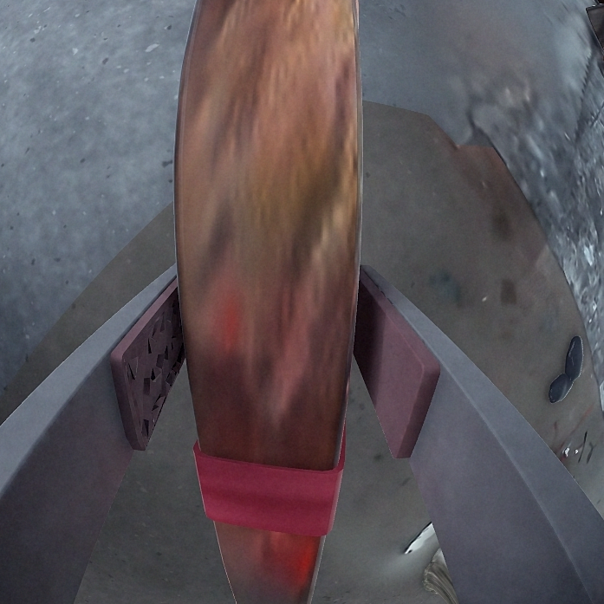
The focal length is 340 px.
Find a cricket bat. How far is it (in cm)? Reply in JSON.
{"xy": [257, 124], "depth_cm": 5.7}
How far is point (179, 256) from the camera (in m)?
0.062
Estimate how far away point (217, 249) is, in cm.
6.0
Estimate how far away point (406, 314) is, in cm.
6.0
